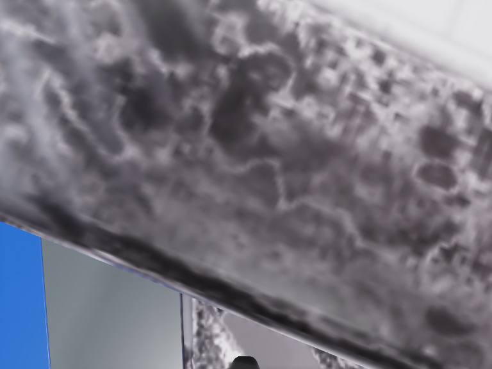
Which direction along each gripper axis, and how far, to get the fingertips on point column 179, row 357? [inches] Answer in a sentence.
Move the gripper 2.3 inches left, 6.8 inches down and 7.7 inches forward.

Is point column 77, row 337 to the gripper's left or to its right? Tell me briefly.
Easy: left.

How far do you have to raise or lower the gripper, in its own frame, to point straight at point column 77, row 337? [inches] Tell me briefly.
Move the gripper 6.1 inches down.

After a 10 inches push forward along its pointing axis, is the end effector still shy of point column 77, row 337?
No

